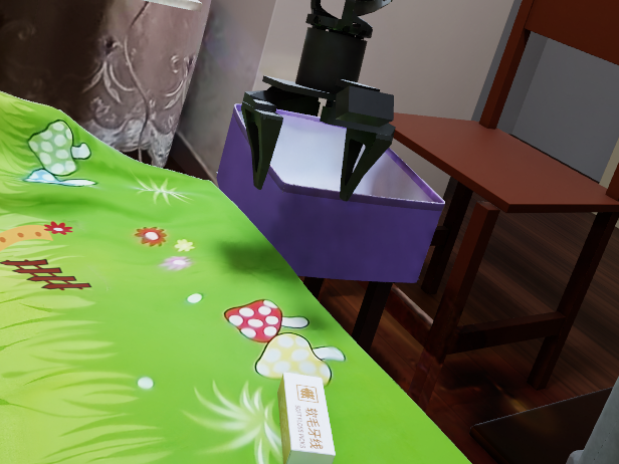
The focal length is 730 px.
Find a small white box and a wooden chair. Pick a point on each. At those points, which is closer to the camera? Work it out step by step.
Small white box: at (307, 400), depth ≈ 51.3 cm
Wooden chair: at (531, 180), depth ≈ 160.0 cm
Compare the depths: 51.3 < 160.0
Answer: small white box
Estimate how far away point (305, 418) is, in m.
0.494
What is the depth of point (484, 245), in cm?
143.0
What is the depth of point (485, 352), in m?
1.903
